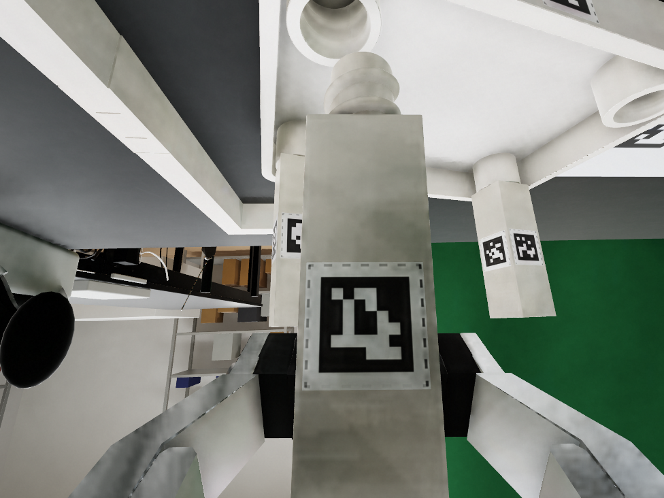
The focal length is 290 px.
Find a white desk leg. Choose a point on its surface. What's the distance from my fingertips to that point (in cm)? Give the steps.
Where the fingertips would meet: at (363, 354), depth: about 8.1 cm
White desk leg: at (368, 247), depth: about 6.7 cm
Ahead = object depth - fingertip depth = 6.7 - 8.1 = -1.4 cm
Right of the fingertips: about 0.1 cm
Down from the fingertips: about -3.0 cm
Distance = sqrt(ahead^2 + right^2 + down^2) = sqrt((-1.4)^2 + 0.1^2 + (-3.0)^2) = 3.3 cm
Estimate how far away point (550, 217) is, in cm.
41.0
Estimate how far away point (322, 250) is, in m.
0.07
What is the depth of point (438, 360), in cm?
6.1
